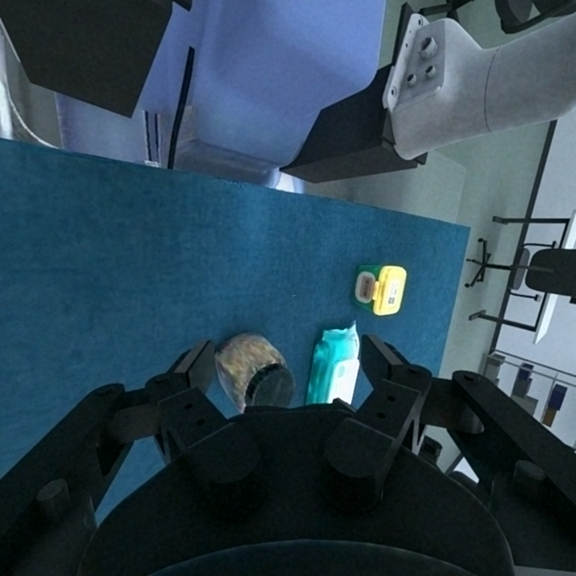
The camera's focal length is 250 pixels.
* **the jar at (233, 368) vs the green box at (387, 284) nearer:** jar
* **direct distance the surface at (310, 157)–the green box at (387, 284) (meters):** 0.378
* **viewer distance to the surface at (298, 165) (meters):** 0.648
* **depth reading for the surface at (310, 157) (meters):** 0.612
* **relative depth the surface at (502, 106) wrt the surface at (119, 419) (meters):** 0.260
